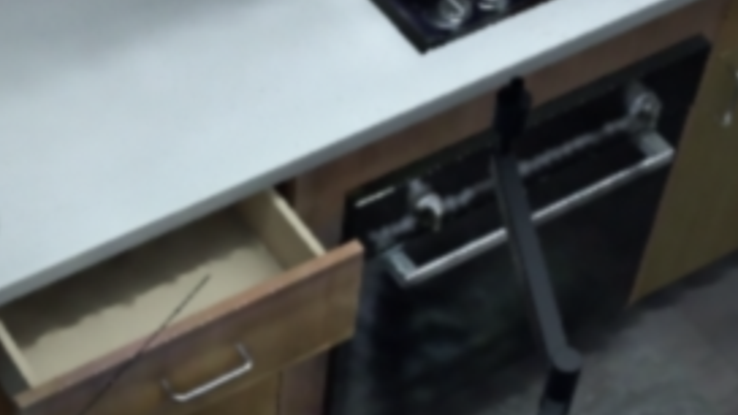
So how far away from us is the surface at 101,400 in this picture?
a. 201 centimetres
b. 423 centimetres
a.
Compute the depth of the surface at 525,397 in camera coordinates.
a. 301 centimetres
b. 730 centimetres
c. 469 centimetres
a.
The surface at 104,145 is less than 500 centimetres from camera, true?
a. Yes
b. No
a.
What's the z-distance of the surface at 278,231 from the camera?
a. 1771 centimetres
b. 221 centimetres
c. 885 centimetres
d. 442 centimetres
b.
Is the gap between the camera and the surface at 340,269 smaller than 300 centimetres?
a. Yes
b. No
a.
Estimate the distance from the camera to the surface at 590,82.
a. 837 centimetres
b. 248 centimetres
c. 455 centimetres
b.
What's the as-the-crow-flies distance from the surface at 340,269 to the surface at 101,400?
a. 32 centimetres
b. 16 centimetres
a.
